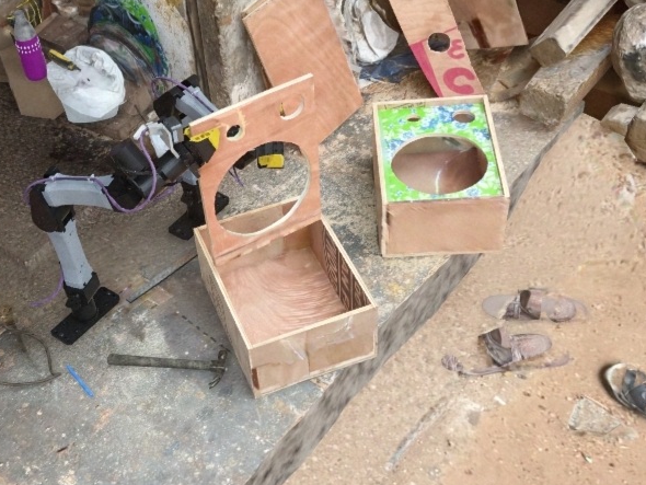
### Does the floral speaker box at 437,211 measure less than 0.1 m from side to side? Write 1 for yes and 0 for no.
0

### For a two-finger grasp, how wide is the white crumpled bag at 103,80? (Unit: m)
0.21 m

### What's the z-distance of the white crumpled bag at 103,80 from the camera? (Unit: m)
2.89 m

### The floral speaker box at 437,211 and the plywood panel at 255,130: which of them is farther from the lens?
The floral speaker box

